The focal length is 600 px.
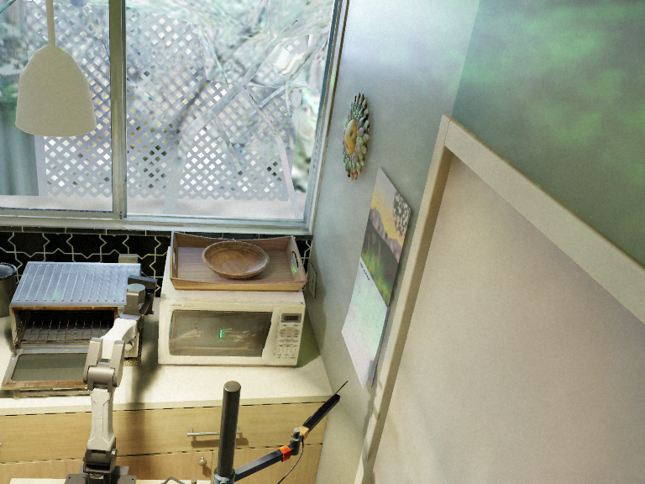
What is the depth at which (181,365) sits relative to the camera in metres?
2.243

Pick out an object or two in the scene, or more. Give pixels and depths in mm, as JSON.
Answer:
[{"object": "wall calendar", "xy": [371, 332], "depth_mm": 1794}, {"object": "brown wooden bowl", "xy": [232, 258], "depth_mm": 2371}, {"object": "white microwave", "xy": [249, 339], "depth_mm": 2219}]

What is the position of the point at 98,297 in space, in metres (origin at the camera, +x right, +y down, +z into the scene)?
(-0.800, 0.197, 2.136)

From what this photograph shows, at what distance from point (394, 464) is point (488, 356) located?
0.621 meters

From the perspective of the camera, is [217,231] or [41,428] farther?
[217,231]

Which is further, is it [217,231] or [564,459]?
[217,231]

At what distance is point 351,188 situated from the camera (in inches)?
82.42

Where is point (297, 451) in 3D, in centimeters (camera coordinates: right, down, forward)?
(-6.5, 54.7, 156.0)

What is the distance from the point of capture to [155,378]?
217.8 centimetres

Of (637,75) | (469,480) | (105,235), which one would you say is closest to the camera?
(637,75)

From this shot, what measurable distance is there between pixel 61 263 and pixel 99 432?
859 millimetres

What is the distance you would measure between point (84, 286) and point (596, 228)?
6.012 feet

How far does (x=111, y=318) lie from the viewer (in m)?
2.350

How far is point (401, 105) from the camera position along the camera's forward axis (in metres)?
1.654

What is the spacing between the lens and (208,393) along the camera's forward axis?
214.9 cm

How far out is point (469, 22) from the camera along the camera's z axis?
127.5cm

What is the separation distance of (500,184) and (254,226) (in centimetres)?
164.5

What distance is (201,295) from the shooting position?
2.151 meters
